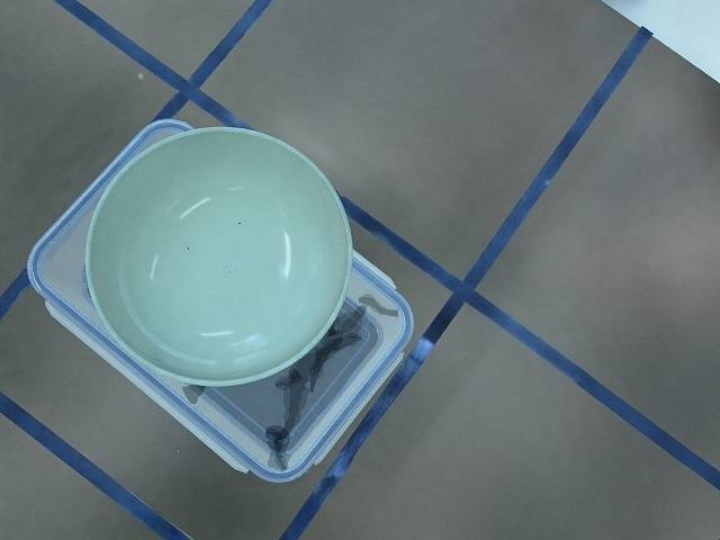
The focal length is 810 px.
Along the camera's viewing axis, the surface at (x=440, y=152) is 57.1 centimeters out.
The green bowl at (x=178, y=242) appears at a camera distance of 46.2 centimeters.
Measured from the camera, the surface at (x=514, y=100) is 58.2 centimeters away.
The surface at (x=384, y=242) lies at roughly 55.5 centimeters from the camera.
